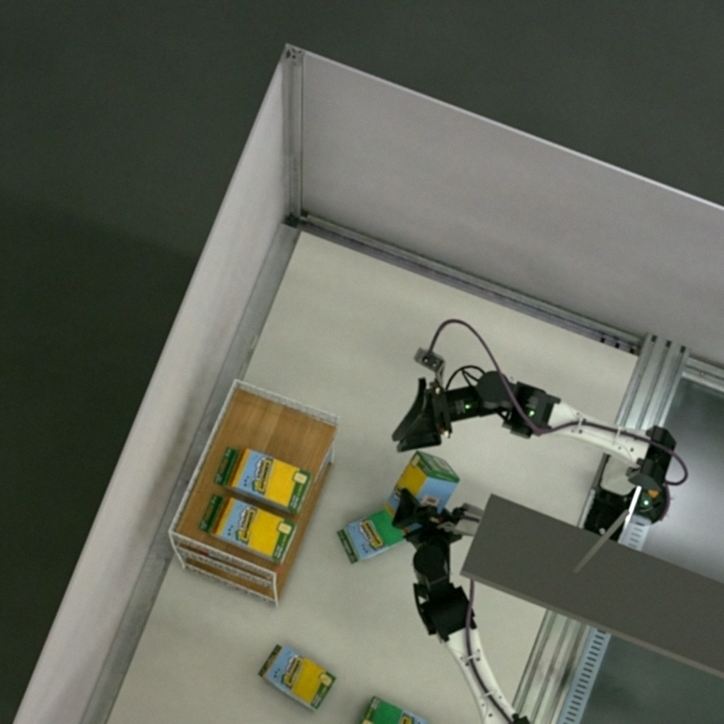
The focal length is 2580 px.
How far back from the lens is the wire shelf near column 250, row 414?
14.9 feet
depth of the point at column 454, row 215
15.5 feet
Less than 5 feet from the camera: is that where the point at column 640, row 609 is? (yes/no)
no
